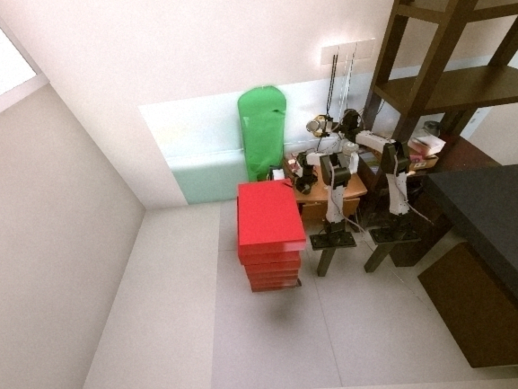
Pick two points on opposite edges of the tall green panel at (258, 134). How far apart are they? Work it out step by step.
Physical size ≈ 27.0 cm
Edge pixels: (242, 136), (283, 131)
Apparent size = √((283 - 242)² + (136 - 131)²) = 41 px
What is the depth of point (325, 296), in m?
1.276
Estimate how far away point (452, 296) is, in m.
1.044
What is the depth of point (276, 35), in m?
1.019
